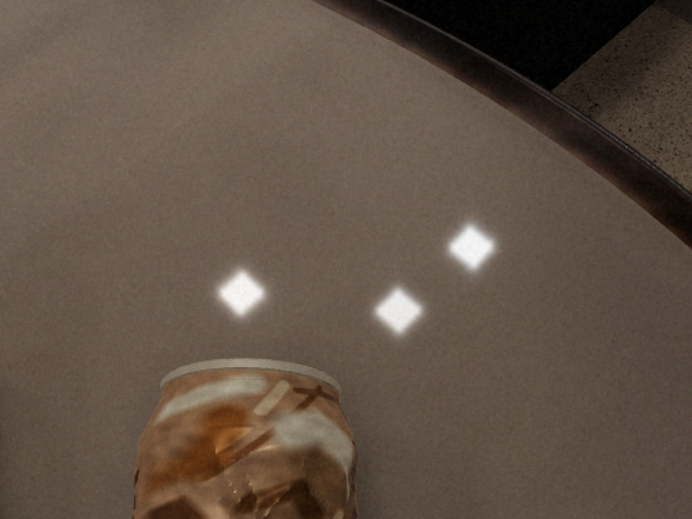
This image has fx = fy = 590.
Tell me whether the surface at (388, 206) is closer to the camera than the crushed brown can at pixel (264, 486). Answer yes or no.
No.
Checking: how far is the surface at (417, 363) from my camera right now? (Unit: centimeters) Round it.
20
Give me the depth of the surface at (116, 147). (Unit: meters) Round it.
0.27
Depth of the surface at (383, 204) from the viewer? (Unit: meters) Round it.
0.24
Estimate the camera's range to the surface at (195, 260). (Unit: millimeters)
233
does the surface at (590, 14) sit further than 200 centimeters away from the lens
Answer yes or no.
No.
